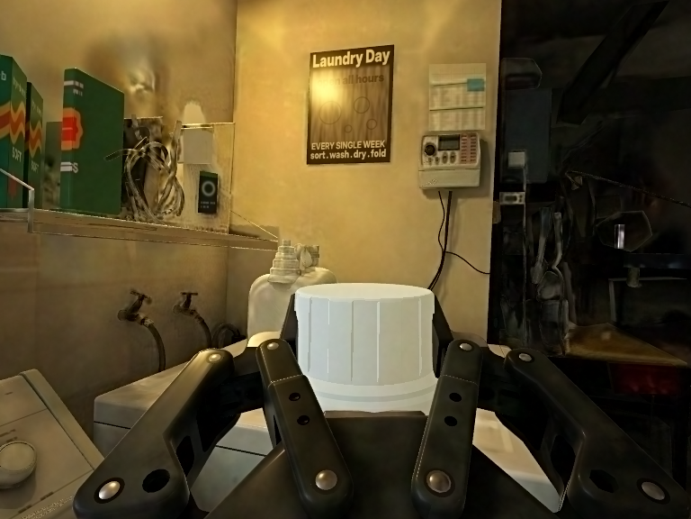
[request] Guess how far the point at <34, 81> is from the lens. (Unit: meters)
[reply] 0.748 m.
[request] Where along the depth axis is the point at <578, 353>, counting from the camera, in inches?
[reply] 53.4 in.
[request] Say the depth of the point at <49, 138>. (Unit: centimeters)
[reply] 74.8 cm.
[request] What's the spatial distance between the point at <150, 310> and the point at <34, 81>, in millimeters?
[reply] 574 mm.
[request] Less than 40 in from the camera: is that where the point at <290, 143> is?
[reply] No.
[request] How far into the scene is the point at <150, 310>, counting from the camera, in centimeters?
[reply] 106.1 cm.
